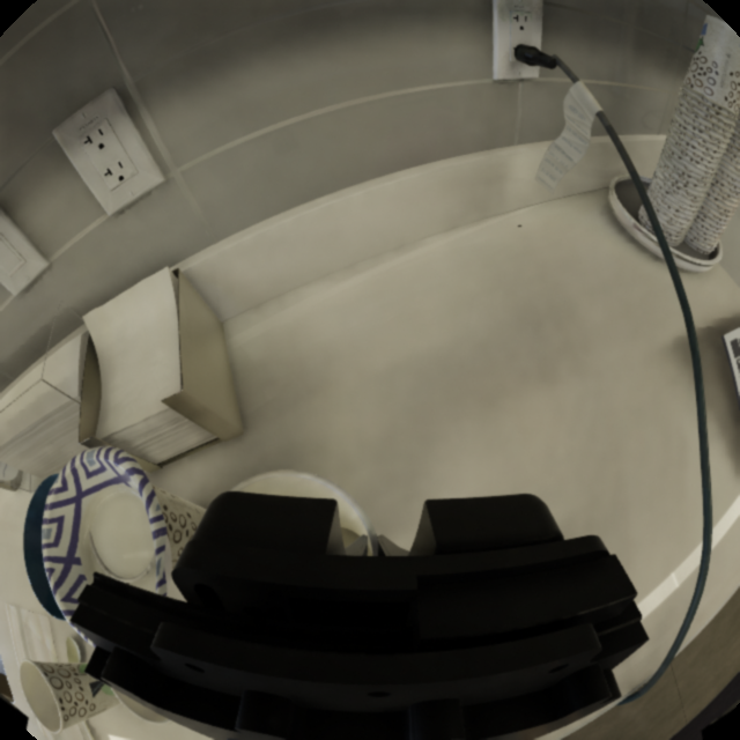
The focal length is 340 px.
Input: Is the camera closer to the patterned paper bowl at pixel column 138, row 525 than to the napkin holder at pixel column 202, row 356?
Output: Yes.
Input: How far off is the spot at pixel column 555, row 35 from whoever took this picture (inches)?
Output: About 8.8 in.
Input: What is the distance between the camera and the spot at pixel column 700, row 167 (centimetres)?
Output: Around 23.6 cm.
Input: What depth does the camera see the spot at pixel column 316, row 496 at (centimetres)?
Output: It's roughly 18.1 cm from the lens.
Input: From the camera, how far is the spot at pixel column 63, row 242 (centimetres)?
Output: Looks like 24.1 cm.
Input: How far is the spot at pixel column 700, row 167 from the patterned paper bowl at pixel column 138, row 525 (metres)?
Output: approx 0.704 m
